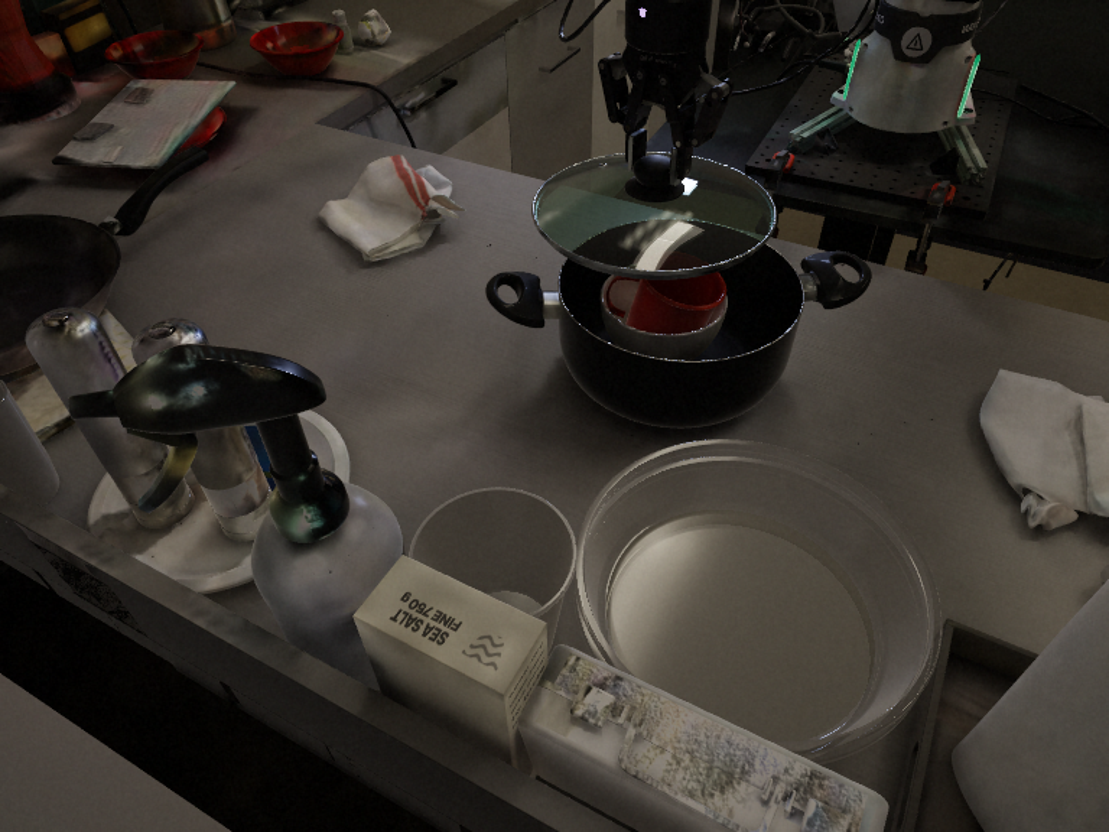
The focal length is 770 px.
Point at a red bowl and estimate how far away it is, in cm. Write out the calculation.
Pixel: (152, 54)
Edges: (105, 53), (199, 56)
Size in pixels = sqrt((199 - 105)^2 + (56 - 53)^2) = 94 px
Real size ≈ 15.9 cm
Distance from the camera = focal length * real size / size in pixels = 770 * 15.9 / 94 = 130.2 cm
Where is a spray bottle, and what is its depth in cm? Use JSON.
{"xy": [335, 569], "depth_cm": 48.7}
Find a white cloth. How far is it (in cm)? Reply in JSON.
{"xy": [1028, 442], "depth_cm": 72.6}
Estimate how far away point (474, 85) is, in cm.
170.8
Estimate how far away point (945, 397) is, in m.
0.803
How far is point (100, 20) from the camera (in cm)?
144.8
